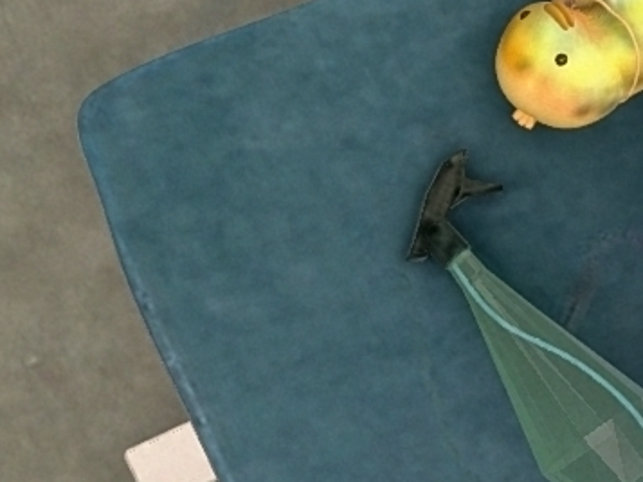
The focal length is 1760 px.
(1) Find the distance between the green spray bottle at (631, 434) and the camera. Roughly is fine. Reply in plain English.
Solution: I'd say 1.2 m.
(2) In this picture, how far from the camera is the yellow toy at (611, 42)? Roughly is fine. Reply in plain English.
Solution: Maybe 1.3 m.
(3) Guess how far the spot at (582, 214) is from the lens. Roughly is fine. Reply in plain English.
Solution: That's 1.3 m.
